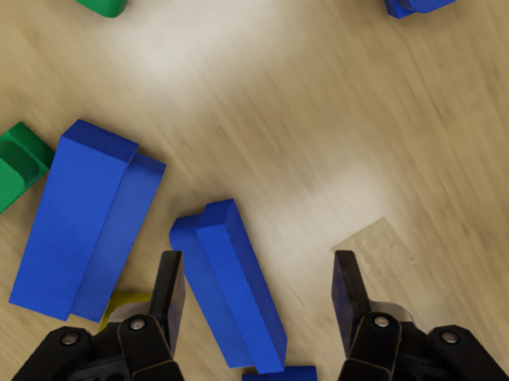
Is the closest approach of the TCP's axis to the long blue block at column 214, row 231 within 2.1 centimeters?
No.
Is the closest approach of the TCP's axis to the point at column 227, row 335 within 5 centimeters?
No.
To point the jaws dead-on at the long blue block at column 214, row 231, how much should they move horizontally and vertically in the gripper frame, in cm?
Left: 2.6 centimeters and down: 3.4 centimeters.
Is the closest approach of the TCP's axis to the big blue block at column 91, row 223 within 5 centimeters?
No.
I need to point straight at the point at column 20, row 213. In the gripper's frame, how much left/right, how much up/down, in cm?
Left: 15.7 centimeters and down: 3.9 centimeters.
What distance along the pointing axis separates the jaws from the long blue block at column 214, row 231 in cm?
Around 8.6 centimeters.
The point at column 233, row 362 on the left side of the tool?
Yes.
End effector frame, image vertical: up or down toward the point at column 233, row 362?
Down.
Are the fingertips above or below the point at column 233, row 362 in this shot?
Above.
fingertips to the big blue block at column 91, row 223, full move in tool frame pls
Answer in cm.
Left: 9.9 centimeters, down: 2.9 centimeters and forward: 8.7 centimeters.
